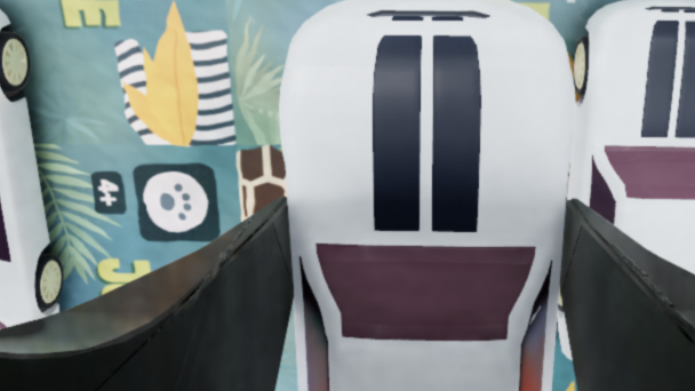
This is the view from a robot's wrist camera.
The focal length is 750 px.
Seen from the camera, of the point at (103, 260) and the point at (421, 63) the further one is the point at (103, 260).
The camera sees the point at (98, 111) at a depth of 26.2 centimeters.
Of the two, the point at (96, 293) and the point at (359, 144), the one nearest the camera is the point at (359, 144).
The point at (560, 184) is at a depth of 13.3 centimeters.
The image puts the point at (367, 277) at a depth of 13.8 centimeters.
